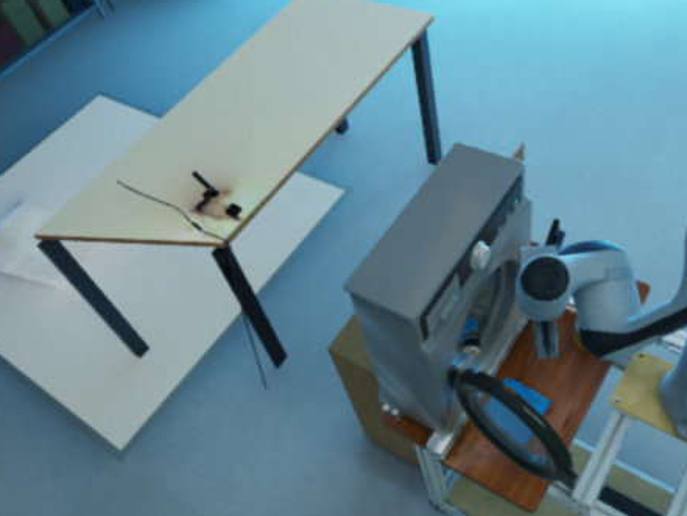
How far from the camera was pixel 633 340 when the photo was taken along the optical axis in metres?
0.949

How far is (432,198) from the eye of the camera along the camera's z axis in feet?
3.854

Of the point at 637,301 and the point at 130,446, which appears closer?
the point at 637,301

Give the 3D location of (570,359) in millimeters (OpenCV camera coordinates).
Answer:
(504, 224, 1455)

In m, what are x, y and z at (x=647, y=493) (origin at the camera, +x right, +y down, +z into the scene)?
(0.839, 0.650, 1.816)

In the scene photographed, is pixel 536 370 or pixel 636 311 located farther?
pixel 536 370

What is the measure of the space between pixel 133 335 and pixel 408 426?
1455 mm

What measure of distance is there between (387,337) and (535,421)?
279 mm

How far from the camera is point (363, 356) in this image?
1.742 metres

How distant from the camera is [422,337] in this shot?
1.093 m

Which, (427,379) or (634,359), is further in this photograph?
(634,359)

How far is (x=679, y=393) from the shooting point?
4.018 ft

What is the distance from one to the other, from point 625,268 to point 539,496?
0.541m

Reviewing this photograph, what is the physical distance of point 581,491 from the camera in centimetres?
124.6

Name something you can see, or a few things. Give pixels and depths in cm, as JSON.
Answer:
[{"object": "washing machine soap drawer", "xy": [449, 301], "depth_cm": 109.5}, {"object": "washing machine door", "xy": [552, 459], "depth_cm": 107.1}, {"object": "grey washing machine", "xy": [388, 275], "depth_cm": 109.0}]

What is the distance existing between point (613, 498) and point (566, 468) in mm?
868

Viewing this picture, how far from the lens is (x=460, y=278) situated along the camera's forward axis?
1128mm

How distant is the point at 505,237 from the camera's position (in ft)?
3.981
